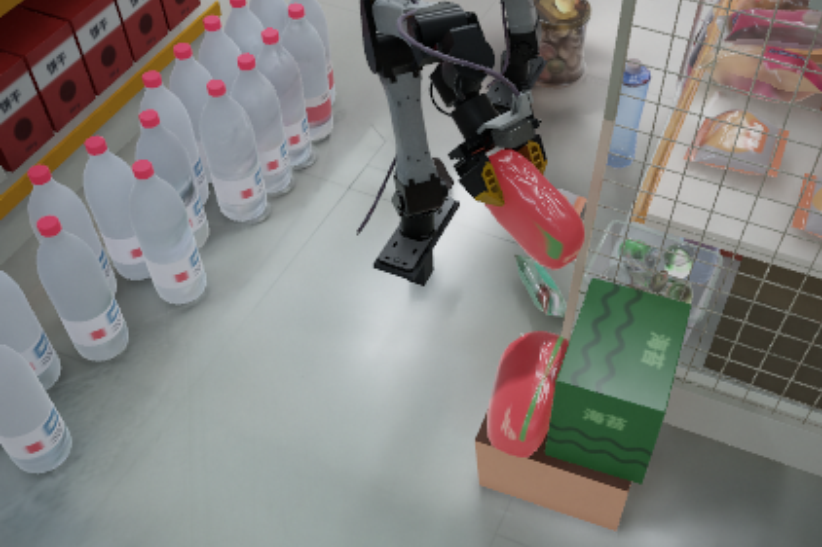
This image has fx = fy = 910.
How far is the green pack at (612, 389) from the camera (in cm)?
136.7
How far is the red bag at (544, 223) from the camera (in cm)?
121.1
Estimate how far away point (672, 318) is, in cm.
133.3
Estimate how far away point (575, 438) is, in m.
1.340
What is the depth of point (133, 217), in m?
1.565
